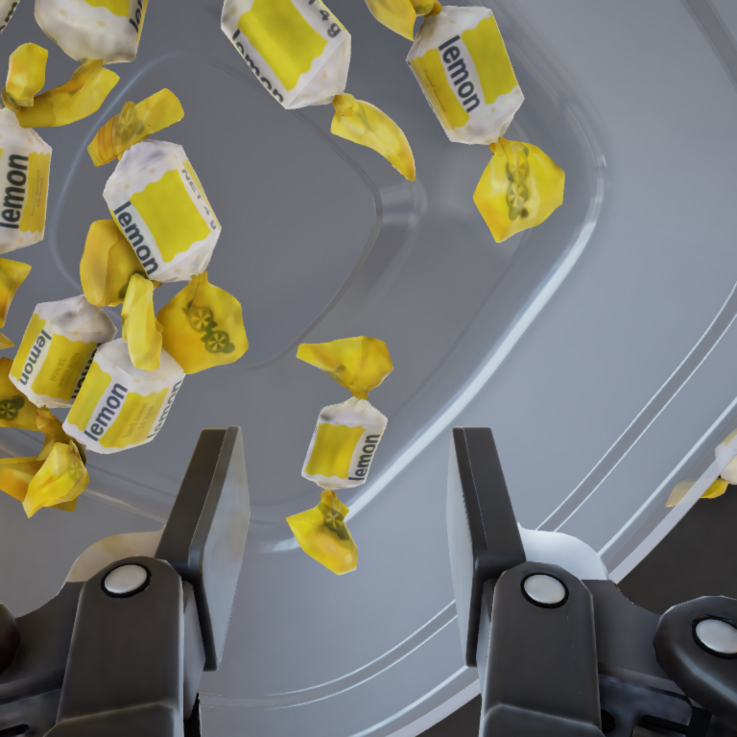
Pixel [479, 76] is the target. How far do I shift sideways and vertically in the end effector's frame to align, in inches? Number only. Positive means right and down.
0.9, -2.6
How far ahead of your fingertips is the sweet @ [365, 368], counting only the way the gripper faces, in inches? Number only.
0.9
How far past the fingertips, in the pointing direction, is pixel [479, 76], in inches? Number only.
1.0
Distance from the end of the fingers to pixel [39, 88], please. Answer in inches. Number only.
3.3
